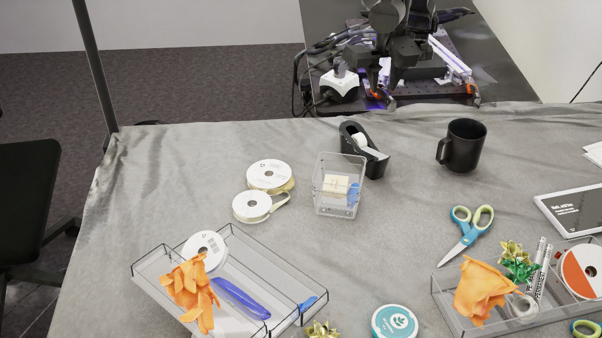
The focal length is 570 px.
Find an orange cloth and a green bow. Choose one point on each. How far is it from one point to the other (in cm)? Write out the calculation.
Orange cloth: pixel (485, 293), depth ~ 95.3 cm
Green bow: pixel (519, 273), depth ~ 95.9 cm
Offset across the image ~ 6.8 cm
Depth offset = 95.9 - 95.3 = 0.6 cm
Distance = sqrt(offset across the image**2 + depth offset**2) = sqrt(6.8**2 + 0.6**2) = 6.8 cm
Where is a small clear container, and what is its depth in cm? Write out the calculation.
Location: (356, 162)
Opposite edges: (313, 169), (363, 176)
Size in pixels = sqrt((363 - 313)**2 + (176 - 169)**2) = 50 px
True size ~ 10.6 cm
Depth = focal length * true size / size in pixels = 570 * 10.6 / 50 = 120.8 cm
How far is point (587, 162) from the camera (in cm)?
131.3
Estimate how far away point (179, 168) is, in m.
1.30
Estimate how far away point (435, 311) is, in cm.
100.2
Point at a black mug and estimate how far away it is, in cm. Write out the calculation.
Location: (461, 156)
Opposite edges: (452, 171), (468, 118)
Size in pixels = sqrt((468 - 452)**2 + (171 - 118)**2) = 55 px
True size ~ 12.5 cm
Depth = focal length * true size / size in pixels = 570 * 12.5 / 55 = 129.5 cm
